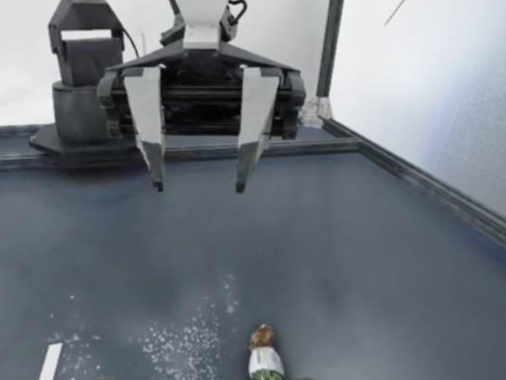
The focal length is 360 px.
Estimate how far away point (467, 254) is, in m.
0.346
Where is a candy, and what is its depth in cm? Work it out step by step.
Position in the image: (261, 379)
Opposite edges: (248, 370), (281, 364)
Size in the image = sqrt((281 - 248)^2 + (370 - 364)^2) = 34 px
Physical size: about 2.1 cm
Distance = focal length * physical size / size in the image = 360 * 2.1 / 34 = 22.2 cm
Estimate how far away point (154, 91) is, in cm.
24.4
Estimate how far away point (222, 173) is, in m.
0.526
